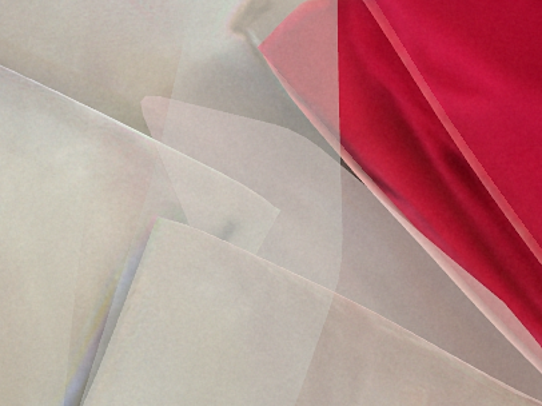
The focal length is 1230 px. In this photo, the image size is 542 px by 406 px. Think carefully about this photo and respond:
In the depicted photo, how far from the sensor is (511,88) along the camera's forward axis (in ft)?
1.00

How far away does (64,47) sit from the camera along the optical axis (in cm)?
38.1

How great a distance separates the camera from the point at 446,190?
330 millimetres

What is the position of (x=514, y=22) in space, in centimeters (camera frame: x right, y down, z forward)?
(6.1, -4.5, 30.9)

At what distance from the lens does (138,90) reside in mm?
378

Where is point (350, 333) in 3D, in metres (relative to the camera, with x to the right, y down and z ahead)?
(0.019, 0.031, 0.290)

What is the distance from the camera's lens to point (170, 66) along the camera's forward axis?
15.18 inches

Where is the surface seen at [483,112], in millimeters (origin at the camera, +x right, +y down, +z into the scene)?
(53, -22, 308)

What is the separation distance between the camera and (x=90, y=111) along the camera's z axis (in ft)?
1.09

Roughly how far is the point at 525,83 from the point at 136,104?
12.4 centimetres

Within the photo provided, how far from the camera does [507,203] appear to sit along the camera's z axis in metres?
0.31

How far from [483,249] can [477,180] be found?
0.02m

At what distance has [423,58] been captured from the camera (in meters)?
0.32

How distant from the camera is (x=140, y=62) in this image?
0.38 meters
